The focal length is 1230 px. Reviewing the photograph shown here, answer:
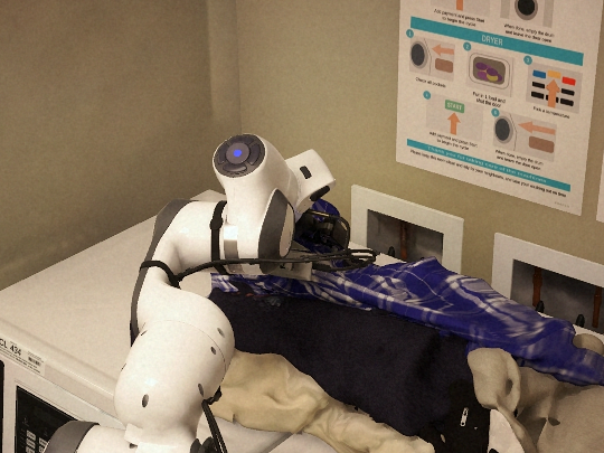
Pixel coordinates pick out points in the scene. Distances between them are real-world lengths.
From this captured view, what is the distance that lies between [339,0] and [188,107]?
404mm

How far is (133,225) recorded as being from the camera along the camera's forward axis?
255.9 centimetres

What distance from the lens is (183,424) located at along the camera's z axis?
1.345 m

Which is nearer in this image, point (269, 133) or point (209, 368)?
point (209, 368)

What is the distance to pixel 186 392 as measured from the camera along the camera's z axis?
1.339 metres

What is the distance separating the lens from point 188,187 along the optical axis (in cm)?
263.1

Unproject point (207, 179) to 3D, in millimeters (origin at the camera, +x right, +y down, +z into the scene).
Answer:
(-204, -101, 2663)

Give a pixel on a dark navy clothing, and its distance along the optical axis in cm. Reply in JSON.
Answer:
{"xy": [400, 374], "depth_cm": 171.3}

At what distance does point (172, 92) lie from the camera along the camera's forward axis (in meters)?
2.514

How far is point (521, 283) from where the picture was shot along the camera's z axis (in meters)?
2.356

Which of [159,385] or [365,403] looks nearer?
[159,385]

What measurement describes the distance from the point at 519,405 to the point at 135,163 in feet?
3.534

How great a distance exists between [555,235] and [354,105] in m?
0.483

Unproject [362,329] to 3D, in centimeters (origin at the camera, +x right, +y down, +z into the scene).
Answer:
(8.9, 15.0, 179.7)

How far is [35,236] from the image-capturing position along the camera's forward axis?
2.392 metres

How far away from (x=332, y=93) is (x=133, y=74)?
1.305 feet

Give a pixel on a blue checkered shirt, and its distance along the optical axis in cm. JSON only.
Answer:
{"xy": [451, 311], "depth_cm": 177.8}

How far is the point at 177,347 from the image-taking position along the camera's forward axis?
1363 mm

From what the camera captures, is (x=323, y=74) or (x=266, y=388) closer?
(x=266, y=388)
